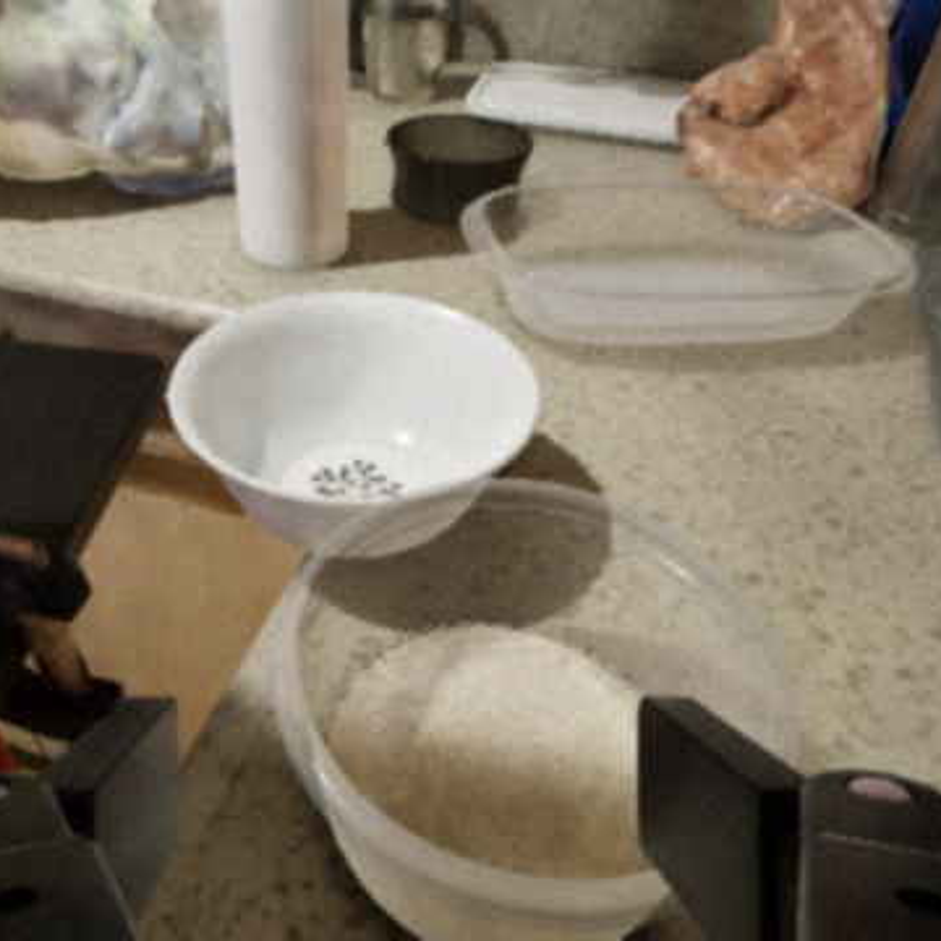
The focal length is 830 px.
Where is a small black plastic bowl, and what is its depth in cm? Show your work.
Pixel: (440, 168)
Endpoints: (395, 171), (522, 171)
Span in pixels = 522 - 395 = 127 px
Physical span ≈ 9.1 cm
Depth = focal length * physical span / span in pixels = 830 * 9.1 / 127 = 59.5 cm
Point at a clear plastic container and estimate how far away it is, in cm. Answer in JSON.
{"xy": [772, 254], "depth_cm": 56.6}
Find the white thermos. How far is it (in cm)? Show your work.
Pixel: (278, 199)
Endpoints: (233, 134), (347, 134)
Span in pixels = 347 - 233 = 114 px
Physical span ≈ 7.0 cm
Depth = focal length * physical span / span in pixels = 830 * 7.0 / 114 = 51.0 cm
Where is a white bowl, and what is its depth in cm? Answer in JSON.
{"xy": [448, 385], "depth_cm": 38.4}
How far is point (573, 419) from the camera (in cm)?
42.9
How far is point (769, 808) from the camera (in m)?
0.080
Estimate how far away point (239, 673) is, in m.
0.310
